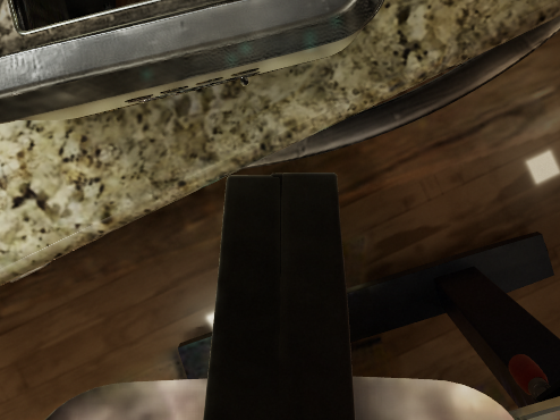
Query: Please determine how far apart pixel (174, 250) and pixel (122, 396) are. Answer in m. Reply in plain English.
Result: I'd say 1.6 m.
Query: What is the direct line distance between pixel (217, 233) and pixel (464, 106) in m? Reply in plain English.
Result: Best guess: 0.5 m.
Query: Estimate depth: pixel (217, 233). Answer in m. Reply in plain English.
Result: Looks like 1.6 m.
Query: So how far away from us is pixel (215, 118) in this picture in m? Reply in plain English.
Result: The camera is 0.7 m from pixel (215, 118).
Query: Is pixel (122, 396) at a shallower depth than pixel (438, 228)? Return a boolean.
Result: True
Query: Could you tell me how far apart pixel (215, 118) and pixel (412, 213) really are in m? Reply in plain English.
Result: roughly 1.0 m
Query: Camera distance of pixel (174, 250) in m? Reply in plain English.
Result: 1.6 m.
Query: i need the depth for pixel (464, 106)
Answer in m. Reply in plain English.
Result: The camera is 1.6 m from pixel (464, 106).
